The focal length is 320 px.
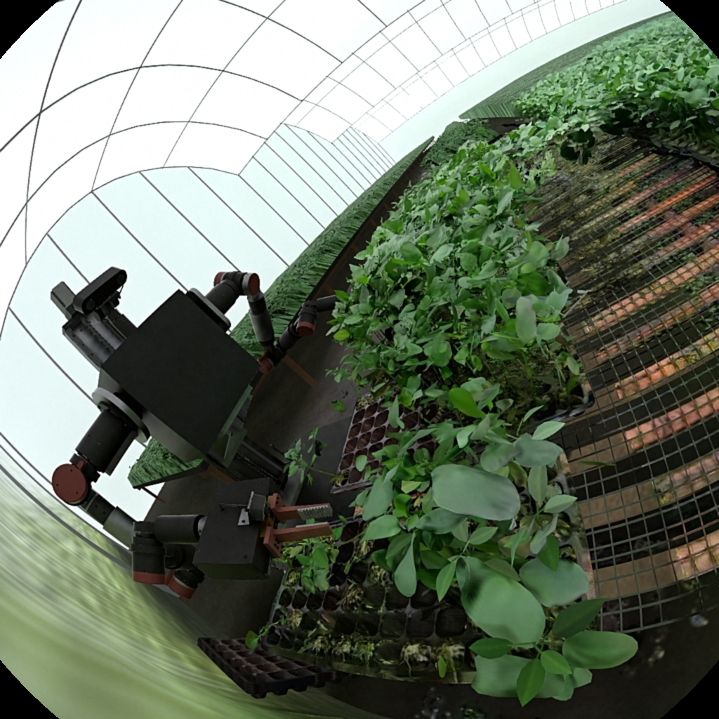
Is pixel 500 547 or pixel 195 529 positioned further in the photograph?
pixel 195 529

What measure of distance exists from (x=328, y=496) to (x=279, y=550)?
1.814 ft

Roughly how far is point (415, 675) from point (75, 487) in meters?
0.619

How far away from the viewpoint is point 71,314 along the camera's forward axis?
645mm

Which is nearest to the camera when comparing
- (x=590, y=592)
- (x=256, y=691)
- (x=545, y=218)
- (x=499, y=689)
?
(x=499, y=689)

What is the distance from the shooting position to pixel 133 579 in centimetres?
31.2

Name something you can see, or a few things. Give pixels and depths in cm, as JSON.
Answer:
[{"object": "green seedling", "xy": [549, 453], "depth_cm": 21.2}, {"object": "seedlings", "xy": [494, 219], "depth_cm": 51.2}, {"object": "small seedling", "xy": [345, 475], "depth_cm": 64.2}, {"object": "long greenhouse bench", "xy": [706, 243], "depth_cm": 32.3}]

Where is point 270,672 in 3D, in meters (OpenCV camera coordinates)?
(-0.159, 0.559, 0.368)

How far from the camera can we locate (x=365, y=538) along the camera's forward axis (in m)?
0.259

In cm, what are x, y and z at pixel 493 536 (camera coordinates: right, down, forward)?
(14.9, 19.7, 30.1)

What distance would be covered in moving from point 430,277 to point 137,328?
625 millimetres

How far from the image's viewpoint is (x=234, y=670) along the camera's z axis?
343mm

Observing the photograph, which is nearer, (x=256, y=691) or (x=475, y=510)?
(x=475, y=510)

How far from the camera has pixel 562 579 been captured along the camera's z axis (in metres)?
0.154

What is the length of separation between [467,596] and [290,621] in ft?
1.338

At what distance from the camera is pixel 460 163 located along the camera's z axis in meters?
1.197

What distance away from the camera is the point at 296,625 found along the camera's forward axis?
400mm

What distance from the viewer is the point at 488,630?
0.506ft
